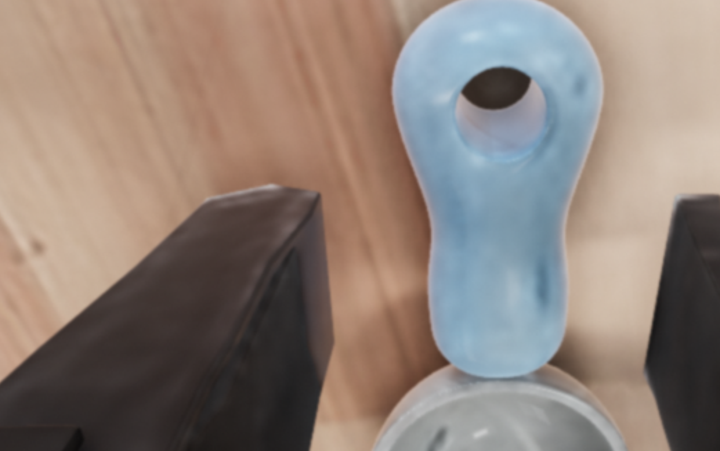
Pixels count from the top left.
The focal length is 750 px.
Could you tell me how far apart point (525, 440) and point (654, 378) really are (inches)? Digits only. 1.6
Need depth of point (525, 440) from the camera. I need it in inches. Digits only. 4.6
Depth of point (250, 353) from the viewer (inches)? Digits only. 2.3
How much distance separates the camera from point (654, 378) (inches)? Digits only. 3.2
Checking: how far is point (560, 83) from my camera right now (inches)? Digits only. 2.8
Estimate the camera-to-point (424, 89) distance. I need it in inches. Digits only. 3.0
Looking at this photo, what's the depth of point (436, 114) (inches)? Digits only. 3.0
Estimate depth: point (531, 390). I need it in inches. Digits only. 3.7
